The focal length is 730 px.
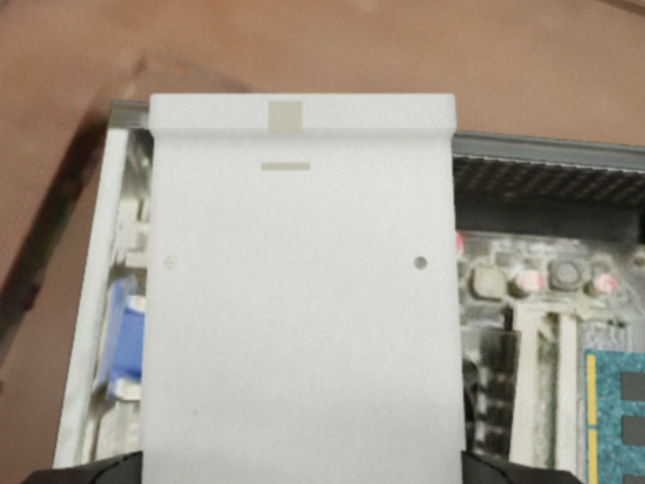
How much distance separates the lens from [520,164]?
230 millimetres

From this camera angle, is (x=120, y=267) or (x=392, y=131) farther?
(x=120, y=267)

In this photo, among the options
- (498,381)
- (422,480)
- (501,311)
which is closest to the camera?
(422,480)

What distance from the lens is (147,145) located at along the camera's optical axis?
241mm

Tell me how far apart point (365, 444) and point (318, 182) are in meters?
0.062

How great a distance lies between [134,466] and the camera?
15.1 cm

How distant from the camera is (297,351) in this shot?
16.6 centimetres

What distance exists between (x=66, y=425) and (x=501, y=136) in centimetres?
14.5

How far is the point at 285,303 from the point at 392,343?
2.6 centimetres

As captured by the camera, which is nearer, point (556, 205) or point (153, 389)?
point (153, 389)

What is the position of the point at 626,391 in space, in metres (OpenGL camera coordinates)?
(0.097, -0.048, -0.234)

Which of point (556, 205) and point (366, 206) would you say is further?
point (556, 205)

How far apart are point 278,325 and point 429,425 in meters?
0.041

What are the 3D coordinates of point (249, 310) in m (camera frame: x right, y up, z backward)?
(-0.017, -0.016, -0.168)

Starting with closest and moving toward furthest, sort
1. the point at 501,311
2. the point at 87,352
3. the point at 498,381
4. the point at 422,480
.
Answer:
1. the point at 422,480
2. the point at 87,352
3. the point at 498,381
4. the point at 501,311

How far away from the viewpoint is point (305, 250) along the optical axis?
0.172 metres

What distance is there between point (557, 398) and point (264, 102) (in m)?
0.134

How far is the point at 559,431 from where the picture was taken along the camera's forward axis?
0.229 metres

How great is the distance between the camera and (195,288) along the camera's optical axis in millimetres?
169

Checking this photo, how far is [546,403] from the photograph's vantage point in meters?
0.231

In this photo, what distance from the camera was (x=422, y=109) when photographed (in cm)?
17.5

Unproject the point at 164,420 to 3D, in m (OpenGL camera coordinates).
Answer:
(-0.036, -0.040, -0.162)

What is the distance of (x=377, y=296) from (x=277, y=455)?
43 mm
